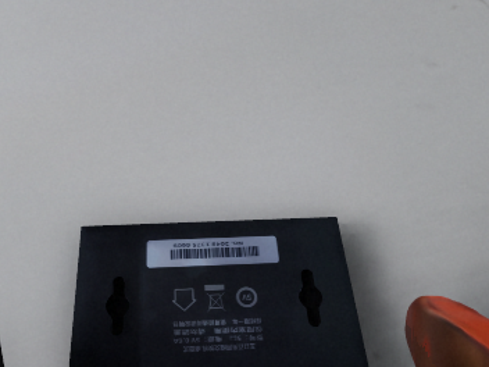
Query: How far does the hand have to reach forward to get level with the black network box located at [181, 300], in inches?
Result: 1.1
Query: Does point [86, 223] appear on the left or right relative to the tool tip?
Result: left
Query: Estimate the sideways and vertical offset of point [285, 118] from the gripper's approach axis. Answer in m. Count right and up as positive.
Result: +0.035, +0.033
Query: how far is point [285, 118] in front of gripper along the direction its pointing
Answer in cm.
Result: 10.8
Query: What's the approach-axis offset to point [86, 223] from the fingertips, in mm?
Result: 71
